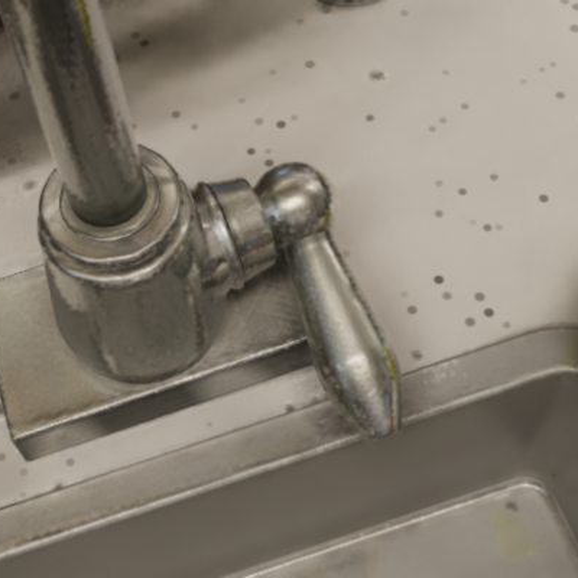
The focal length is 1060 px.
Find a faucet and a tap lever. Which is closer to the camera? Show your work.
Faucet: pixel (88, 130), depth ≈ 21.1 cm
Tap lever: pixel (361, 361), depth ≈ 26.3 cm
Comparison: 21.1 < 26.3
Closer to the camera: faucet
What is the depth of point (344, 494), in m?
0.317
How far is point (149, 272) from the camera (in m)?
0.245
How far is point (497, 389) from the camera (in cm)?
29.1
